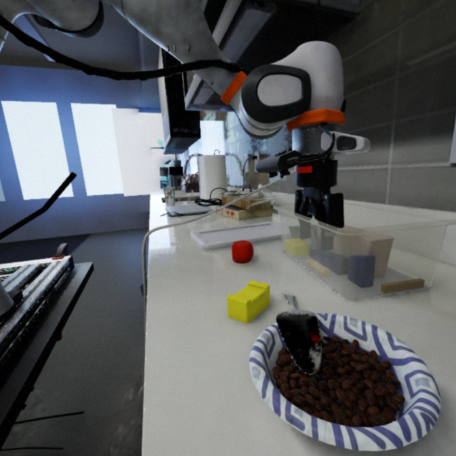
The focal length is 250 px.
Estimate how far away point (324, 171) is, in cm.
44.3
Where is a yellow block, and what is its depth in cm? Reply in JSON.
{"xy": [253, 299], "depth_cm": 35.9}
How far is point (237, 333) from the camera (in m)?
0.330
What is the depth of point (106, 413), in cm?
124.6
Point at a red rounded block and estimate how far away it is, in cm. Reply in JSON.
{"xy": [239, 249], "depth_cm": 57.1}
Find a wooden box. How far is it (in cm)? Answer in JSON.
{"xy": [254, 214], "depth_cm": 114.5}
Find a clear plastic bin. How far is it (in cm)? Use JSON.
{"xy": [388, 240], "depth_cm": 37.6}
